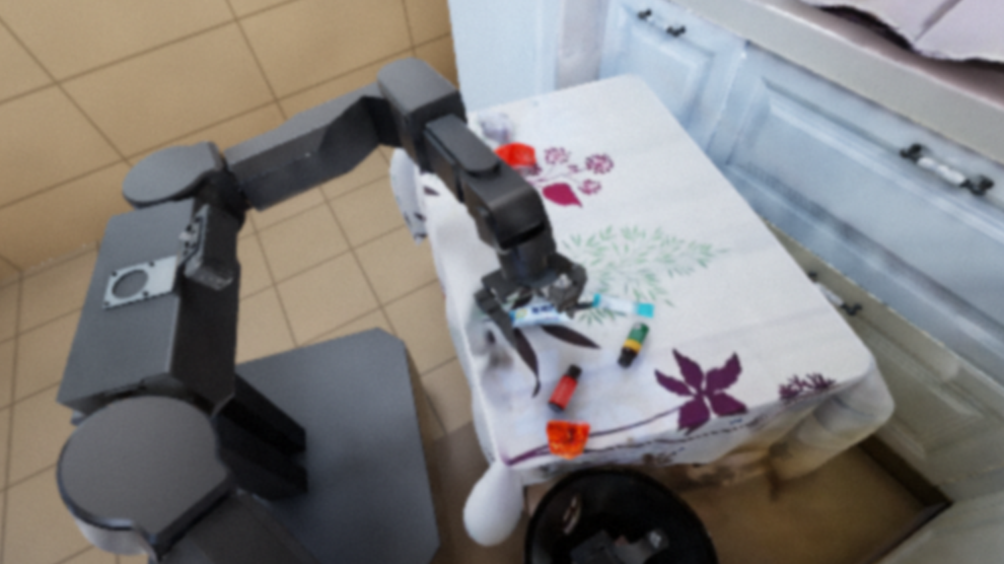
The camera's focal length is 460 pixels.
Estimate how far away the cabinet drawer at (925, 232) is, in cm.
80.9
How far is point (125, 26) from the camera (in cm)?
146.9
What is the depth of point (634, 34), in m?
1.150
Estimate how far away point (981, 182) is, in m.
0.701
